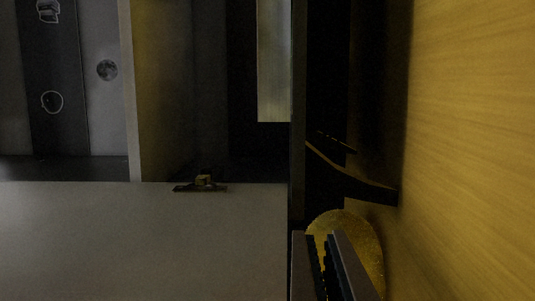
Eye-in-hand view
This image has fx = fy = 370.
Still short of the surface at x=465, y=286 after the jaws advance 5 centimeters straight ahead? (yes/no) Answer: Yes.
Tell me whether the surface at x=465, y=286 is above or below the gripper axis in the wrist view, and how far. (in cm) Answer: 10.2 down
Estimate how far the surface at x=280, y=43 sits to the left or right of the gripper tips. (in cm) Answer: 0.3 to the left
